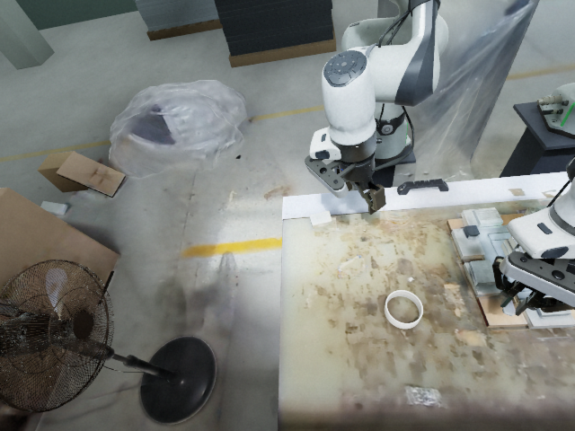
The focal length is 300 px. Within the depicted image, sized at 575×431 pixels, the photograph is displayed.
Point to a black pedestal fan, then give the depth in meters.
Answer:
(181,379), 1.524 meters

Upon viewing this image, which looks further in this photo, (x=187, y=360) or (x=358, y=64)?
(x=187, y=360)

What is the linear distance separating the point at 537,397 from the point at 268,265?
4.730 feet

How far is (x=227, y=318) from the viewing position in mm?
1715

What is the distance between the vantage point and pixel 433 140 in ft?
5.932

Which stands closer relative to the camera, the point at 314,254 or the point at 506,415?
the point at 506,415

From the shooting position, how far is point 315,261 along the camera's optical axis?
0.826 m

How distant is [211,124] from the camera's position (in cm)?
242.8

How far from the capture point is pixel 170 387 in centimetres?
151.0

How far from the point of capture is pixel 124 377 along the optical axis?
1.611m

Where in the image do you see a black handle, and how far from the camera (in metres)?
(441, 185), 0.888 metres

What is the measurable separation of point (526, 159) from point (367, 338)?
0.940m

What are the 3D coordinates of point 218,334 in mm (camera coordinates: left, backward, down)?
(385, -1667, 667)

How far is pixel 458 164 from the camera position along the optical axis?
2054mm

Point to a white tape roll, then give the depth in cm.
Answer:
(406,294), 71.0 cm

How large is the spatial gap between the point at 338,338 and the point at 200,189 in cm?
195.7

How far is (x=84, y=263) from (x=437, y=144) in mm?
2322

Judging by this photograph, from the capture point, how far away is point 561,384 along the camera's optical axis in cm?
57.7

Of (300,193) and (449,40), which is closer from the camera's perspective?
(449,40)

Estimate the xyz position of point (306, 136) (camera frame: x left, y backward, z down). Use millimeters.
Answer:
(-168, -2584, -682)
